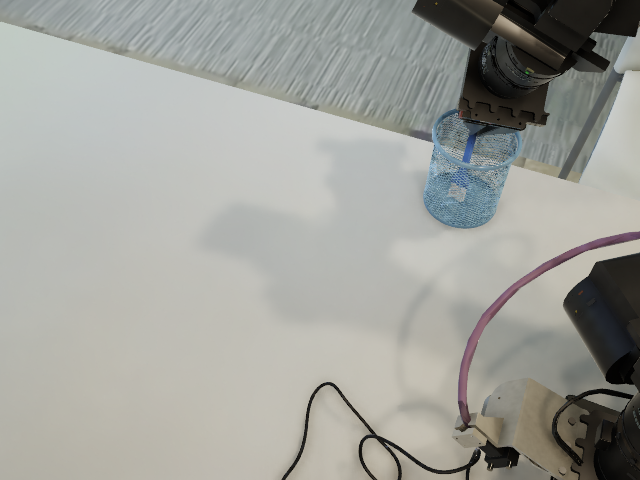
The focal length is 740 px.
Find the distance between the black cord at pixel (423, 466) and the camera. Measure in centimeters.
54.7
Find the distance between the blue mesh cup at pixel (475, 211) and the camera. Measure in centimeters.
79.6
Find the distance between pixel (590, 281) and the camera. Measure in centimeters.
48.7
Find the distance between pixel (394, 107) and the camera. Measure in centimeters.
250.0
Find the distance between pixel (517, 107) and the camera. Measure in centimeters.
65.5
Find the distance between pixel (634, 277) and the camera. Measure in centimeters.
46.3
